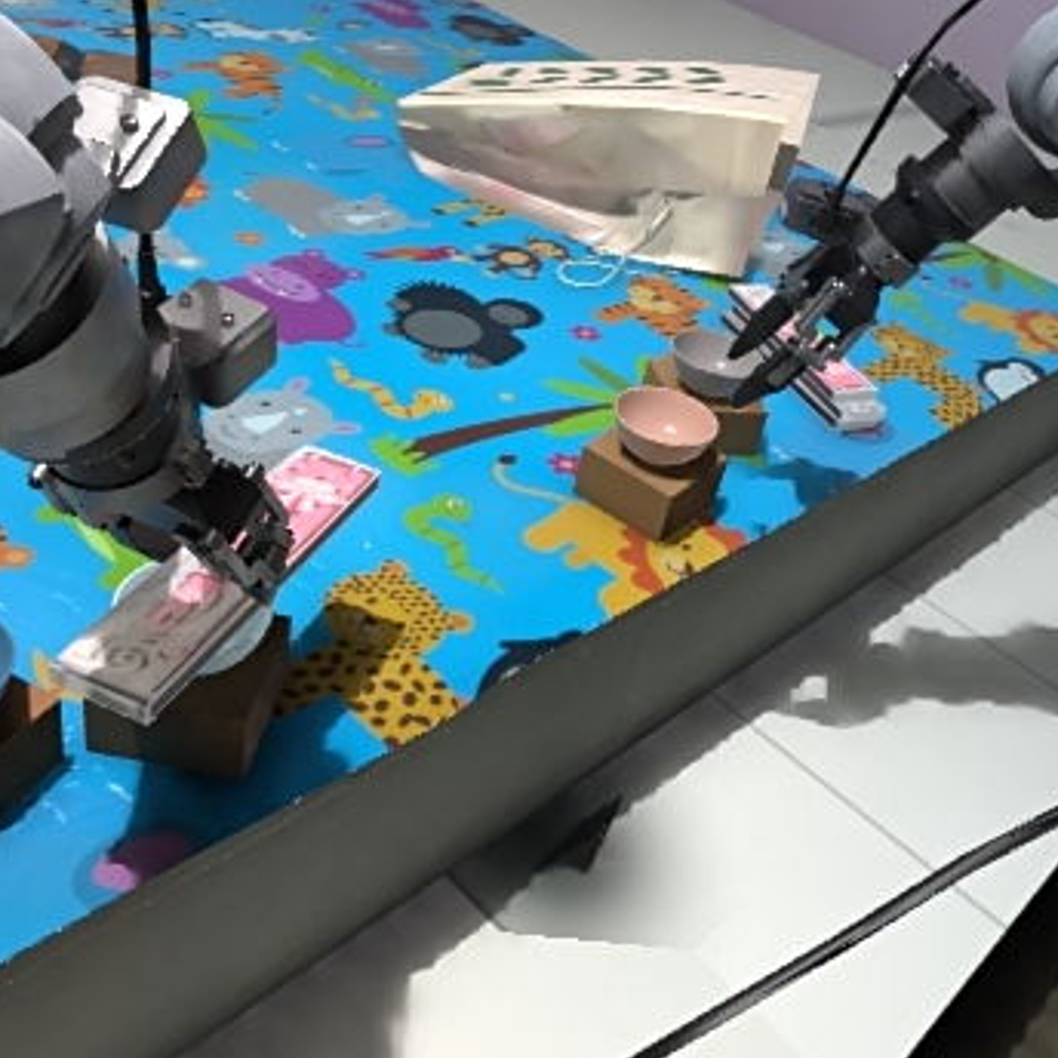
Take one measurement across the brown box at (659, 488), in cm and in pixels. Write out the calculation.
Real size ≈ 10.8 cm
Endpoints: (578, 469), (713, 502)
Size in pixels = √((713 - 578)² + (502 - 469)²) = 139 px
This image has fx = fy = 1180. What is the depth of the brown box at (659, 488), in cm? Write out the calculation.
Depth = focal length · real size / size in pixels = 1180 · 10.8 / 139 = 91.7 cm
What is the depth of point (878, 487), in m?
1.130
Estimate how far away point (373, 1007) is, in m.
0.769
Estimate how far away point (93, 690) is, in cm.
49.7
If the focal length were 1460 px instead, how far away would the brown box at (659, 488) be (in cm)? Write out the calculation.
Depth = focal length · real size / size in pixels = 1460 · 10.8 / 139 = 113.4 cm
